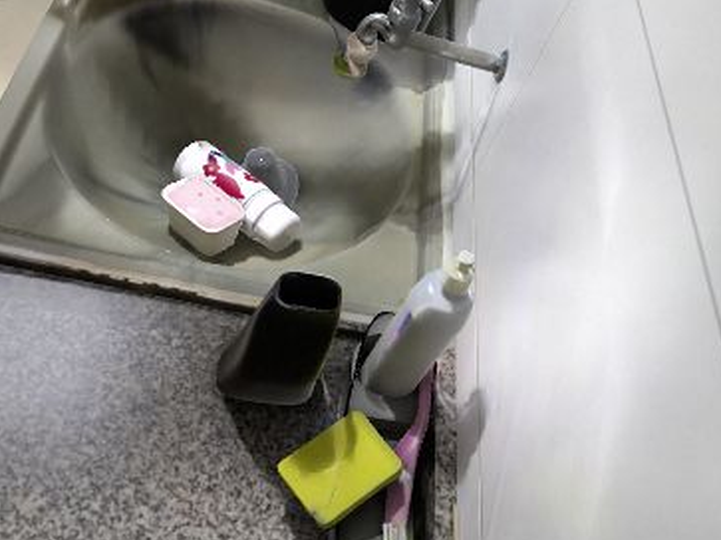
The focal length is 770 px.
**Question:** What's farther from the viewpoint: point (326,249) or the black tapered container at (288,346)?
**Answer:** point (326,249)

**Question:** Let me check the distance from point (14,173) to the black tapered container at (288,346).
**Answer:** 16.1 in

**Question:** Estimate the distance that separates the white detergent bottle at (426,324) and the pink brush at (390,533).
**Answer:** 7.7 in

